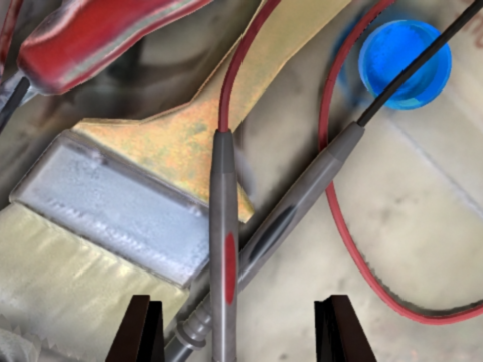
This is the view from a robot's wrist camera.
left or right from the gripper to the red multimeter lead wire seen at (380, 293): Right
tool tip to the red multimeter lead wire seen at (380, 293) along axis: 9.1 cm
Euclidean distance to the black multimeter lead wire seen at (375, 107) from fingertips: 10.7 cm
fingers to the spot at pixel (2, 63) forward along the approach axis: 8.3 cm
the spot at pixel (56, 145) gripper-relative location: Left 6.4 cm, up 2.3 cm, forward 8.6 cm
claw alignment to the spot at pixel (325, 158): Right 3.1 cm, up 1.8 cm
offset from gripper axis to the spot at pixel (2, 63): Left 7.9 cm, up 5.2 cm
